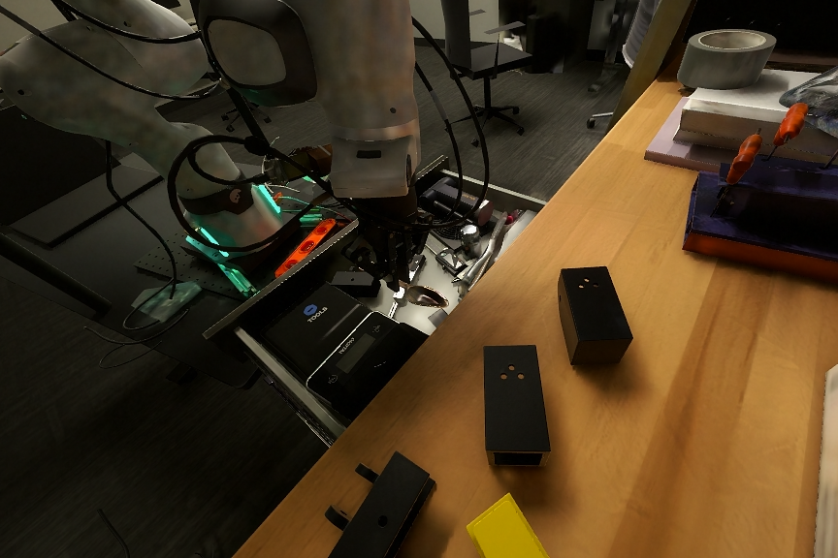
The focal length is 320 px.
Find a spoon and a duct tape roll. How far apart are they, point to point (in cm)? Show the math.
Spoon: at (418, 298), depth ≈ 44.5 cm
Duct tape roll: at (738, 54), depth ≈ 43.3 cm
Offset across the image ≈ 54.0 cm
Depth offset = 44.5 − 43.3 = 1.2 cm
Total distance = √(offset across the image² + depth offset²) = √(54.0² + 1.2²) = 54.0 cm
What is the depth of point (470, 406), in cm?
28.9
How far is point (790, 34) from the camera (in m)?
0.499
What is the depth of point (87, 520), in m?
1.117
